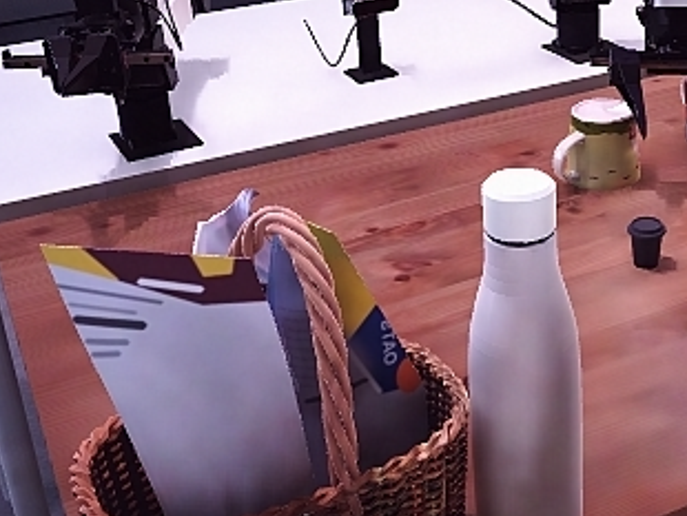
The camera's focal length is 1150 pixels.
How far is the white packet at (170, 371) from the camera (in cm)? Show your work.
Real size ~ 9.3 cm
Endpoints: (110, 397), (276, 326)
Apparent size = sqrt((276 - 110)**2 + (397 - 326)**2) = 181 px
Depth = focal length * real size / apparent size = 1150 * 9.3 / 181 = 59.1 cm
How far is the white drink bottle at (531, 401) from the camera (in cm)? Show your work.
Real size ~ 6.7 cm
Endpoints: (470, 404), (580, 399)
Apparent size = sqrt((580 - 470)**2 + (404 - 399)**2) = 110 px
Depth = focal length * real size / apparent size = 1150 * 6.7 / 110 = 70.0 cm
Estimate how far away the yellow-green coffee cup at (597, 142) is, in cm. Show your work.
Real size ~ 10.1 cm
Endpoints: (597, 100), (597, 189)
Apparent size = 189 - 100 = 89 px
Depth = focal length * real size / apparent size = 1150 * 10.1 / 89 = 130.5 cm
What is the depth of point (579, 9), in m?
1.592
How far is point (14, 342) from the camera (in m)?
2.396
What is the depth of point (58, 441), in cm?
87.1
